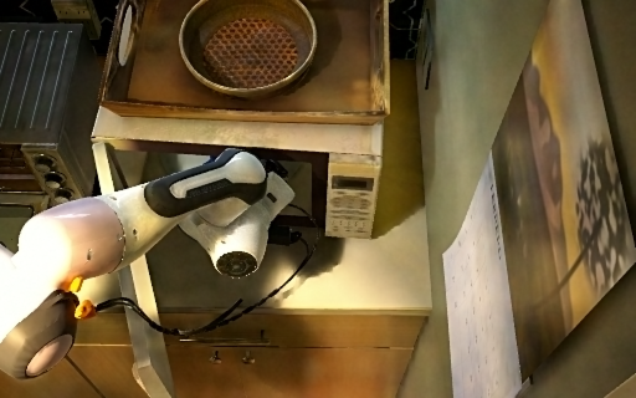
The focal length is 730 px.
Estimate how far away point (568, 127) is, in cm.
64.6
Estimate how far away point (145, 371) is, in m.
1.107
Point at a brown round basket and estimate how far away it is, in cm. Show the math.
Position in the image: (229, 56)
Edges: (180, 50), (315, 50)
Size in pixels = 315 - 180 = 135 px
Actual size ≈ 24.8 cm
Distance from the camera = focal length * actual size / size in pixels = 730 * 24.8 / 135 = 134.1 cm
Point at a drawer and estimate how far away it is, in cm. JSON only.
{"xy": [381, 328], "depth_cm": 156.8}
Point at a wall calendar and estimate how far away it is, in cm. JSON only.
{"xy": [536, 270], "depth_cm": 72.8}
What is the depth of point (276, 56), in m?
1.370
